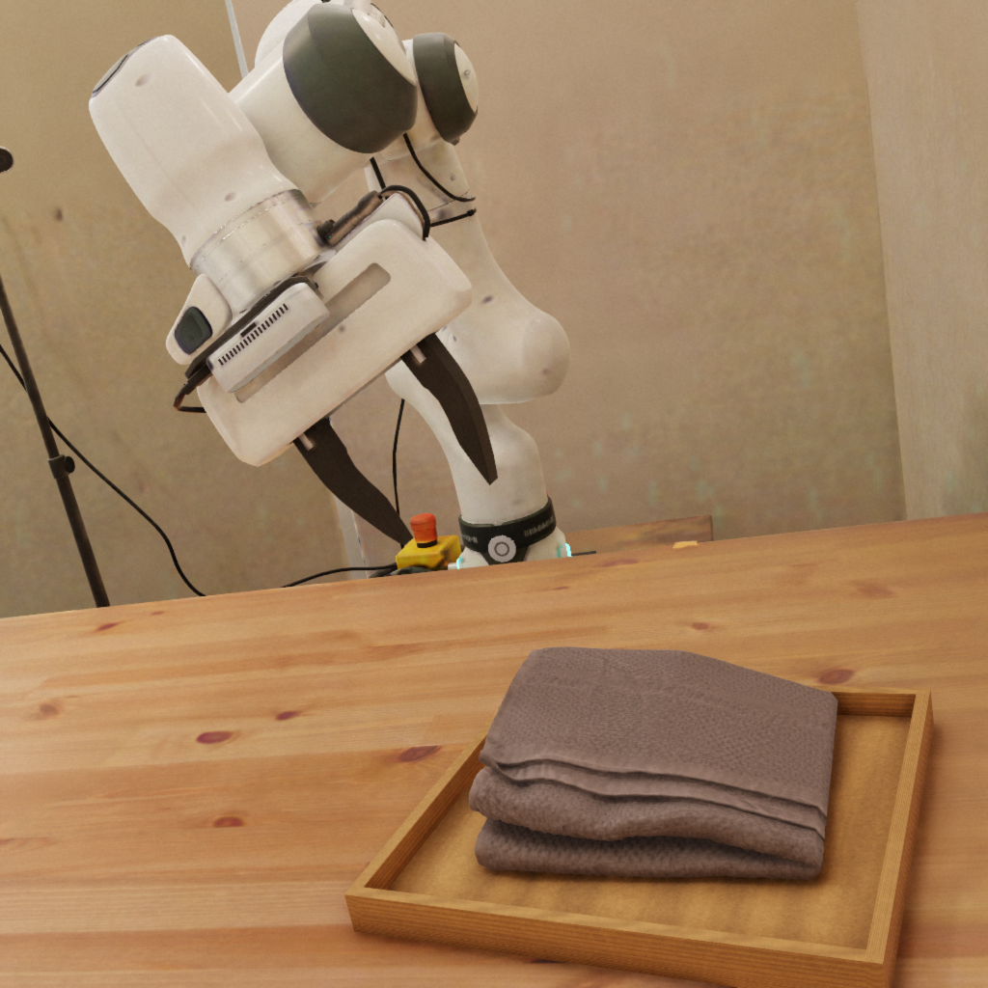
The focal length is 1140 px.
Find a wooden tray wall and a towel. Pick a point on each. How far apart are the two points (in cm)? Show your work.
Wooden tray wall: at (387, 873), depth ≈ 66.9 cm
Towel: at (581, 797), depth ≈ 65.0 cm
Gap in the image plane ≈ 12.3 cm
Depth gap = 66.9 − 65.0 = 1.9 cm
Total distance = √(gap in the image plane² + depth gap²) = √(12.3² + 1.9²) = 12.4 cm
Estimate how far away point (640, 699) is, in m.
0.721
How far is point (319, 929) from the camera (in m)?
0.657
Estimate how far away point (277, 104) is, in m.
0.757
